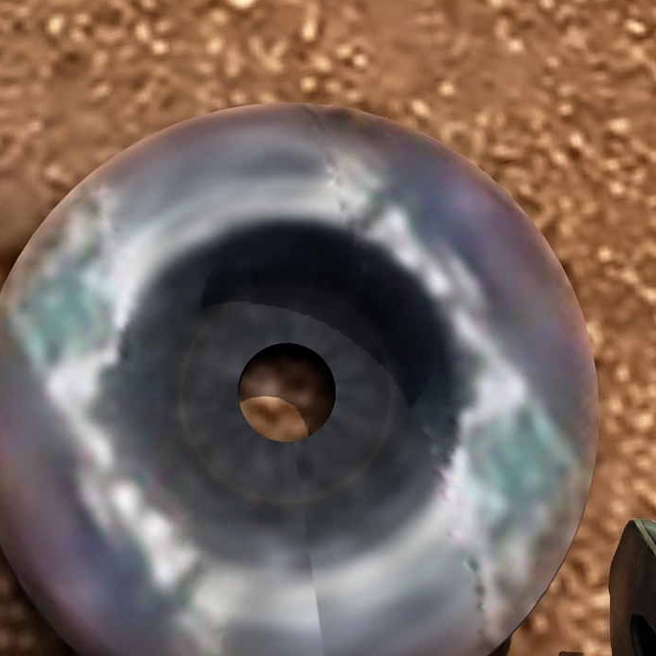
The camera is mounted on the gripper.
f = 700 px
Query: to reach the small grinding disc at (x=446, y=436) do the jaws go right? Write 1 for yes and 0 for no.
Result: 1
Query: would 7.2 cm of forward travel leave the gripper short of point (x=492, y=226)
Write 1 for yes and 0 for no.
Result: 0
Query: In the direction the gripper is pointing, how far off is the small grinding disc?
Result: Around 1.3 cm.
Query: How far past the fingertips, in the pointing direction, is point (x=162, y=490)?
Result: Around 0.8 cm.
Query: Looking down the gripper's axis, how far ahead of the tips is point (x=45, y=45)?
Result: Around 6.9 cm.
Query: Work out how far left or right point (x=162, y=490) is from the claw.
Result: 1.8 cm left.
Query: Point (x=45, y=45), left of the hand or right of it?
Result: Left.
